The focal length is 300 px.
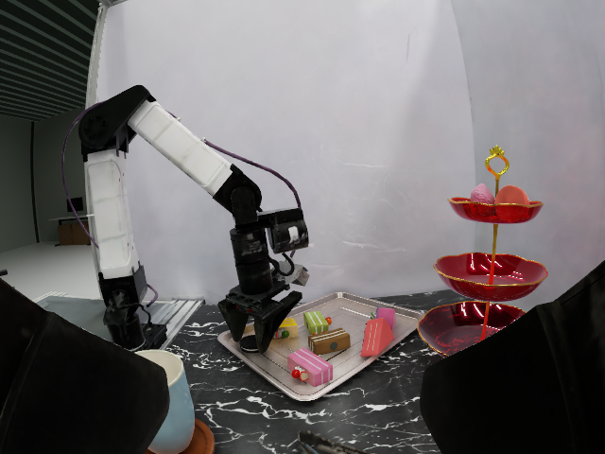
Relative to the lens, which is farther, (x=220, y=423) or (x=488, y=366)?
(x=220, y=423)

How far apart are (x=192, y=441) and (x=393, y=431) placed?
23.1 cm

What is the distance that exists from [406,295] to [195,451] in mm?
593

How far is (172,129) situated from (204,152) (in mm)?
63

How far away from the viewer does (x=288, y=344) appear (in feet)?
1.649

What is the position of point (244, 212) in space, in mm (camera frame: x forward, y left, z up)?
(432, 85, 22)

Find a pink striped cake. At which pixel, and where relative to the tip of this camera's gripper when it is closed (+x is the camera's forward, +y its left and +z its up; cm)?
(302,363), offset (33.2, -0.2, -16.4)

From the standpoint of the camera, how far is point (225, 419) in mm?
312

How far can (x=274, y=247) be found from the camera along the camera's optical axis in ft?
1.566

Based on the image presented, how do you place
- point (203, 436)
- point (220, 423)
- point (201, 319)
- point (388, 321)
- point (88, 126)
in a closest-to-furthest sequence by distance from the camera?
point (203, 436) < point (220, 423) < point (88, 126) < point (388, 321) < point (201, 319)

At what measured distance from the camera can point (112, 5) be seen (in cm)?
63.1

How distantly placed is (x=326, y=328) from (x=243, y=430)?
0.259m

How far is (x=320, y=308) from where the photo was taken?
65.7 cm

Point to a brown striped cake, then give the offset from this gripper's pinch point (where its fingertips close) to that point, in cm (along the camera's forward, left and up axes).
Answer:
(317, 341), offset (39.8, -2.5, -15.6)

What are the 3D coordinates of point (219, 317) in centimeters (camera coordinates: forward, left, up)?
(62.8, 18.4, -20.1)

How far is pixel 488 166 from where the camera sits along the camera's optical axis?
379 millimetres

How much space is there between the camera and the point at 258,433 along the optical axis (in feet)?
0.950

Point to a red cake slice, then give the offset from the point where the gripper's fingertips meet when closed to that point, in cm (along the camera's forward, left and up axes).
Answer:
[372, 342], offset (38.0, -11.4, -15.4)

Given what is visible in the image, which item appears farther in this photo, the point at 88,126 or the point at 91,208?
the point at 91,208

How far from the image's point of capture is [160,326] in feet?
1.745
